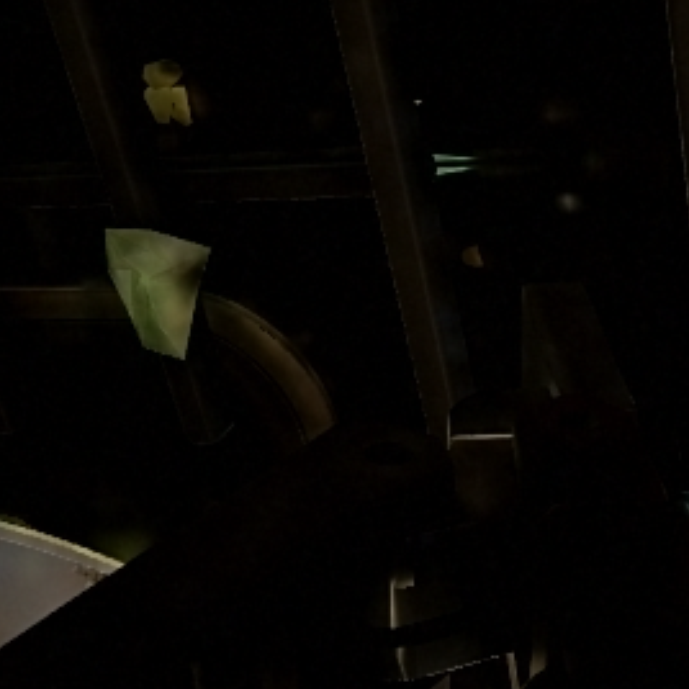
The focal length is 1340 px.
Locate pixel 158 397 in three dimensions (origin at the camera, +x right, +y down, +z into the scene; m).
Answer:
(-0.047, 0.013, 0.341)

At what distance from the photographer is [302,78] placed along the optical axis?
297 mm

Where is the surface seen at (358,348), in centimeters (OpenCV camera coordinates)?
(0.4, 0.1, 31.9)

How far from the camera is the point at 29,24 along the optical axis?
1.054 feet

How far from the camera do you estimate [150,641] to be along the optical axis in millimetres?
96

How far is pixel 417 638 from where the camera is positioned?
0.12 metres

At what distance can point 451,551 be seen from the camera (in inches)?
4.69

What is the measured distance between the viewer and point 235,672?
0.331ft

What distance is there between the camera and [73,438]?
0.36 metres

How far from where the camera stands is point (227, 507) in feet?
0.37

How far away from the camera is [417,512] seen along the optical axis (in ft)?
0.38
